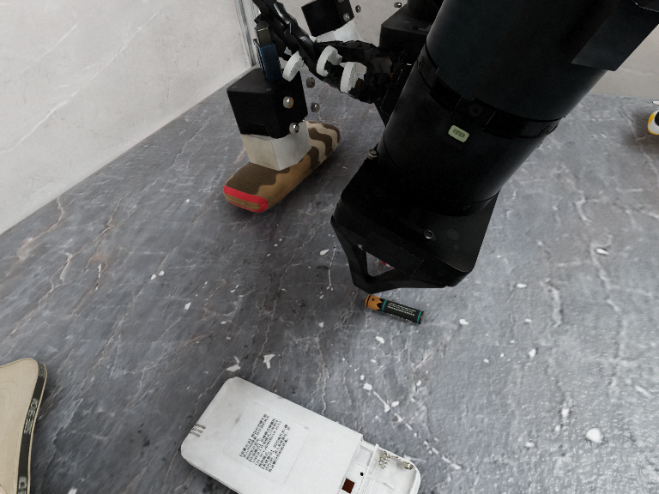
Q: Estimate the distance between the camera and the surface at (305, 462).
A. 39 cm
B. 128 cm
C. 70 cm
D. 21 cm
A: D
Q: Estimate the distance between the camera and the surface at (647, 32).
A. 2 cm
B. 11 cm
C. 1 cm
D. 5 cm
A: B
Q: Estimate the distance between the camera and the surface at (631, 183).
A. 62 cm
B. 38 cm
C. 24 cm
A: B
